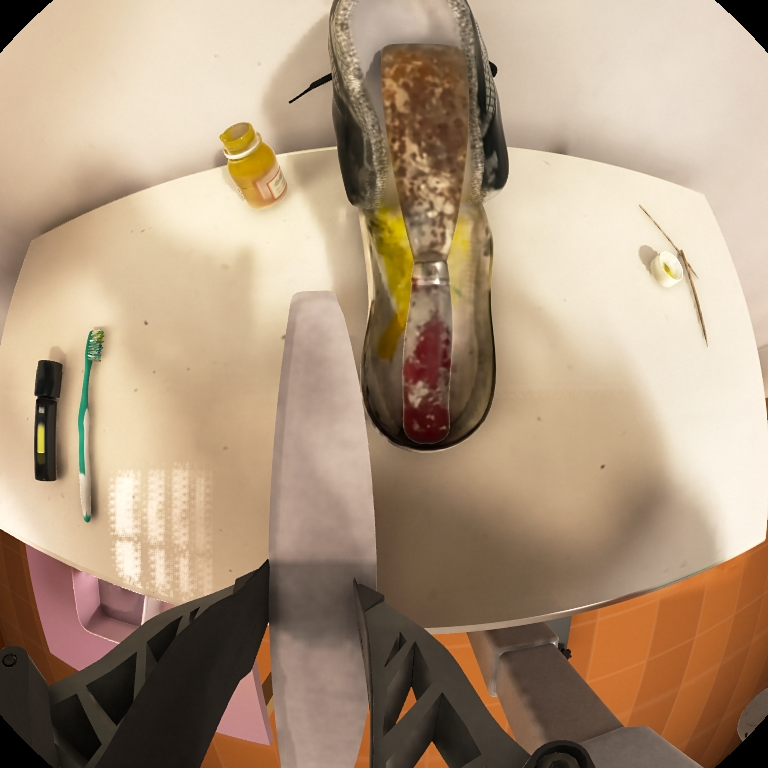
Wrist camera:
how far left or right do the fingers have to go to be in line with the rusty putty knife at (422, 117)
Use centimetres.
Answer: Right 3.4 cm.
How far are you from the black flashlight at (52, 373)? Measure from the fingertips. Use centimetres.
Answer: 35.3 cm.
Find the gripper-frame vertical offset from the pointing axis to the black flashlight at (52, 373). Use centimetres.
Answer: Up 5.5 cm.
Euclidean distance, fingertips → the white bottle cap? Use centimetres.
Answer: 37.3 cm.
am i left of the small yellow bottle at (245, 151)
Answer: No.
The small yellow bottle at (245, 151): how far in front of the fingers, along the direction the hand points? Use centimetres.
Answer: 14.3 cm.
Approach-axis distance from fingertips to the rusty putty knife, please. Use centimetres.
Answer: 5.5 cm.
